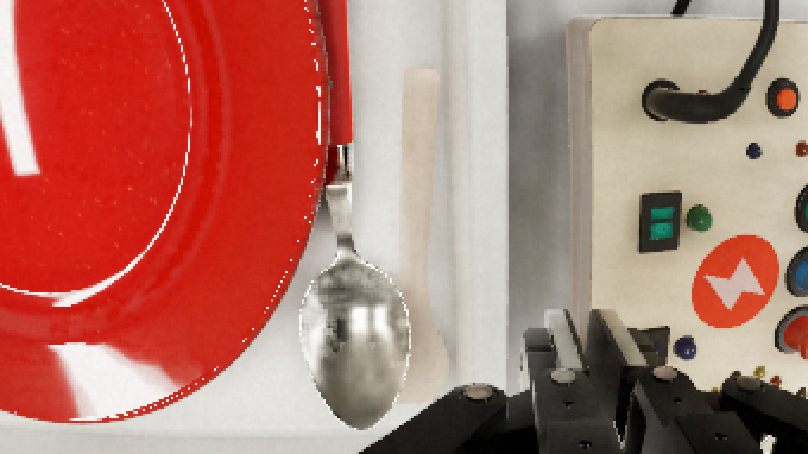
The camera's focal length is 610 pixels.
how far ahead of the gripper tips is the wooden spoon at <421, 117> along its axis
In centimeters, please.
Roughly 5.4 centimeters
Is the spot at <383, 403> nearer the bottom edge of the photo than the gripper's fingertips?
Yes
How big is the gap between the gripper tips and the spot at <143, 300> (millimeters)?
Roughly 158 millimeters
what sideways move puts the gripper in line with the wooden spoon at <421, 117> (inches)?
Left 1.8 inches
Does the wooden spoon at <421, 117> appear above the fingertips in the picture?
Yes
